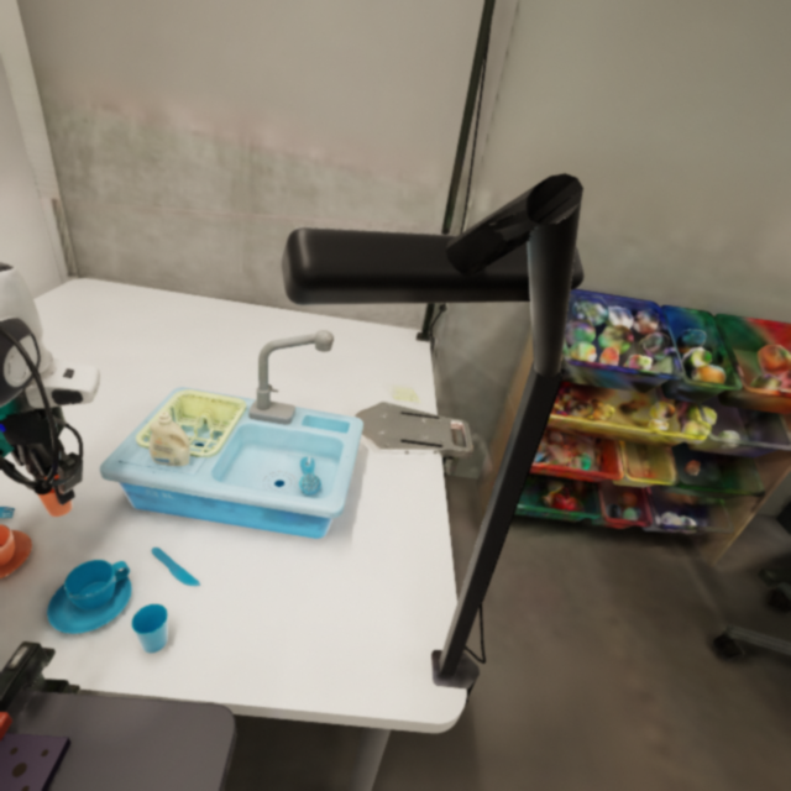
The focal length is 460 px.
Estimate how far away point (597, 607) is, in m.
1.54
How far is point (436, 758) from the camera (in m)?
1.11
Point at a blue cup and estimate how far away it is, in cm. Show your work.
Pixel: (100, 580)
Endpoints: (81, 564), (112, 595)
Span in pixels = sqrt((112 - 81)^2 + (595 - 564)^2) = 44 px
Real span: about 6.2 cm
Depth = focal length * real span / span in pixels = 460 * 6.2 / 44 = 64.8 cm
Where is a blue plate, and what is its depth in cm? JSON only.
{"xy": [67, 622], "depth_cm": 61.2}
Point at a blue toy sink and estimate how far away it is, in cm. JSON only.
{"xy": [237, 472], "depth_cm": 83.8}
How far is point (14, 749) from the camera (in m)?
0.40
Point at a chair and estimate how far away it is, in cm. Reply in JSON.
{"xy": [723, 643], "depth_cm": 143.9}
